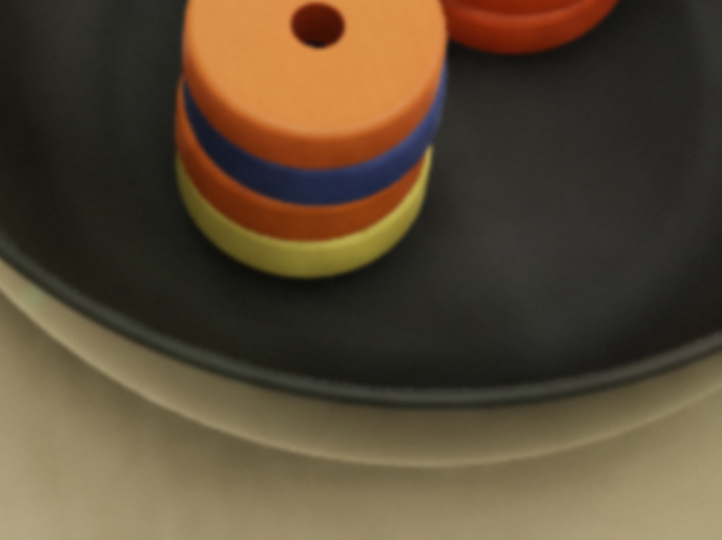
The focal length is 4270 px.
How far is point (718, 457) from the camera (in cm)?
61.1
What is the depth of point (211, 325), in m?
0.618
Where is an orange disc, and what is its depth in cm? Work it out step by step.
Position in the image: (353, 122)
Edges: (183, 44), (445, 44)
Apparent size = 445 - 183 = 262 px
Real size ≈ 3.7 cm
Distance from the camera = focal length × real size / apparent size = 4270 × 3.7 / 262 = 60.3 cm
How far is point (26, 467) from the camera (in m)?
0.613
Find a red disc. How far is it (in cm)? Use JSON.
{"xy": [510, 34], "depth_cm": 63.4}
